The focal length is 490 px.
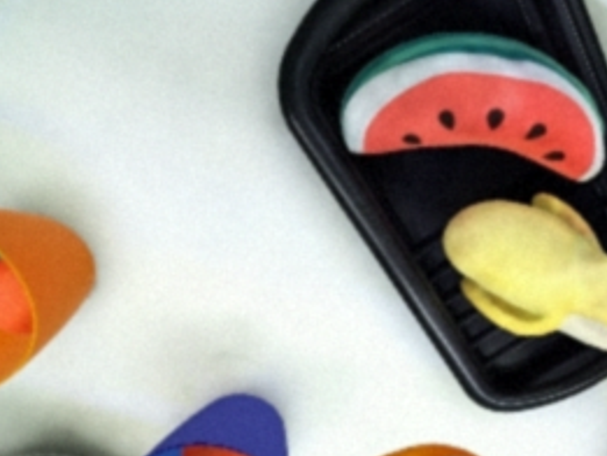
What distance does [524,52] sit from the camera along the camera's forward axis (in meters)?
0.225

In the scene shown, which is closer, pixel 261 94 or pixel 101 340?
pixel 261 94

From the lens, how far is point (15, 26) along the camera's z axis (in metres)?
0.304

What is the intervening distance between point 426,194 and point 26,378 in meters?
0.252

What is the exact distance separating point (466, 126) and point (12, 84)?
21.7 cm

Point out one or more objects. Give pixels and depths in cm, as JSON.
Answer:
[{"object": "banana toy", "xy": [573, 287], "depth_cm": 21.9}, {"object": "watermelon toy", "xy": [531, 108], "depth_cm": 22.0}]

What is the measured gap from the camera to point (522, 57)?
223mm

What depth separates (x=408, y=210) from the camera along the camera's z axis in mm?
287

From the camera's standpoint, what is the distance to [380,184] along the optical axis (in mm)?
287

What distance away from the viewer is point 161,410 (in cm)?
32.5

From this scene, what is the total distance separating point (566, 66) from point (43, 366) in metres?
0.334

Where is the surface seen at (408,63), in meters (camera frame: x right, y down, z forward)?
(0.051, -0.070, 0.233)

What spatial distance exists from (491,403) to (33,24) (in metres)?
0.297

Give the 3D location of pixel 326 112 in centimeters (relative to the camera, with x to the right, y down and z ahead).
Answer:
(1.9, -5.7, 28.6)

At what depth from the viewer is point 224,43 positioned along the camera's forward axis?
291 mm

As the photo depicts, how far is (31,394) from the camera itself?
1.092 ft
